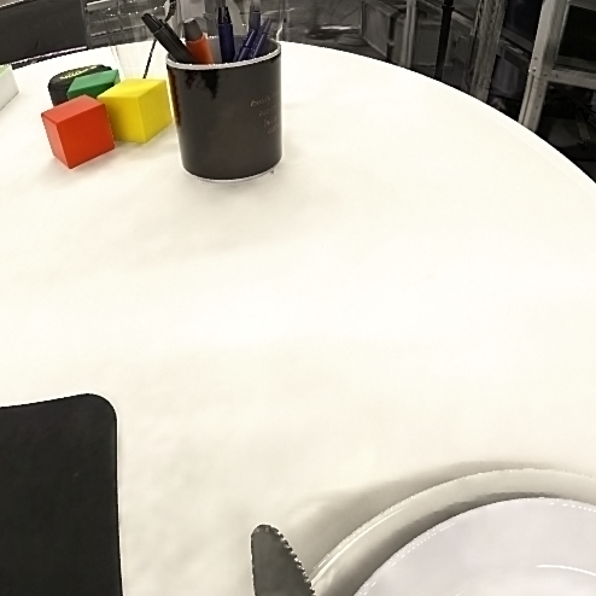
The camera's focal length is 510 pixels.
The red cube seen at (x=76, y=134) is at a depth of 417 millimetres.
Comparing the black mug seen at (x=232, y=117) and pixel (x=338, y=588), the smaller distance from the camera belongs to pixel (x=338, y=588).
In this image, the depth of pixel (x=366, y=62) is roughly 637 millimetres.
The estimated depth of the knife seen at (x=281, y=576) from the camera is 152 millimetres.
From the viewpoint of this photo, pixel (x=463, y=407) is 249 millimetres away.
